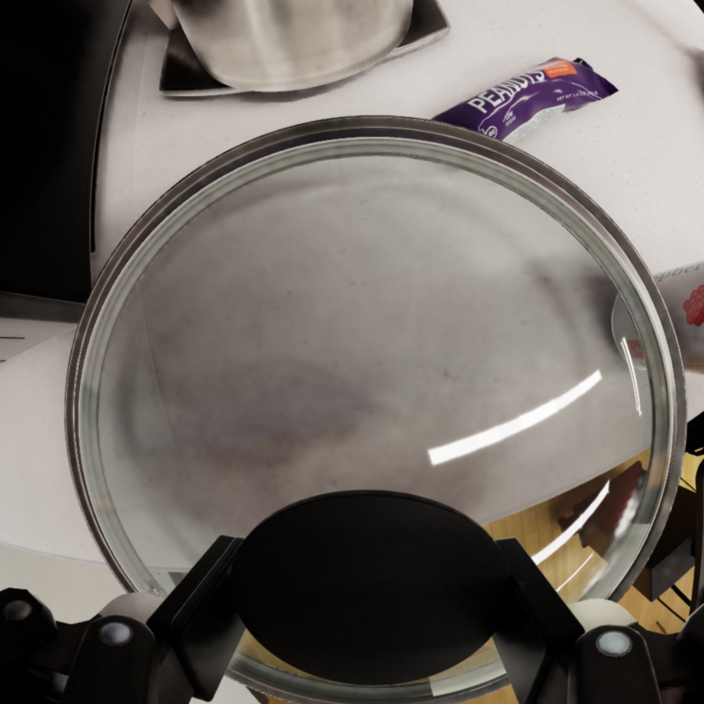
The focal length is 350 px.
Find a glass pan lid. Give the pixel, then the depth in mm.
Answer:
[463,290], 87 mm

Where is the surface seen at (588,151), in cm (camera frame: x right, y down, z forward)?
(15.3, -12.9, 16.1)

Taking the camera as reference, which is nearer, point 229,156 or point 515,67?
point 229,156

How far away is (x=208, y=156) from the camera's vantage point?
17.7 centimetres

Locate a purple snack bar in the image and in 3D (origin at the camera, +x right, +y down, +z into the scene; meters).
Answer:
(518, 98), at (0.090, -0.140, 0.139)

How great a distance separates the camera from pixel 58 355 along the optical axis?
0.188m

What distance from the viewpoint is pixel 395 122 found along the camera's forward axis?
0.106 meters

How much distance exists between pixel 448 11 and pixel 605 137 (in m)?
0.153

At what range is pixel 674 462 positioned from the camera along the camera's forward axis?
101 mm

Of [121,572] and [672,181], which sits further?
[672,181]

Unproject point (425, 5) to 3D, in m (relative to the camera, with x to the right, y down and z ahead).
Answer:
(0.047, -0.245, 0.153)

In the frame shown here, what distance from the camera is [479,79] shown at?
164 millimetres

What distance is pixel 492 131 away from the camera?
0.484 ft

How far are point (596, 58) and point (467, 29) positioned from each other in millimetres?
117

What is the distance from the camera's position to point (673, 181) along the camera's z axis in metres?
0.156

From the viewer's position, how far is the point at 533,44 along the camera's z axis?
16.0cm

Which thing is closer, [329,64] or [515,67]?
[329,64]

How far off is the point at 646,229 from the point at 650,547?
194 mm

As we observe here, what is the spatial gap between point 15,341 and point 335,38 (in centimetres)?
23.8
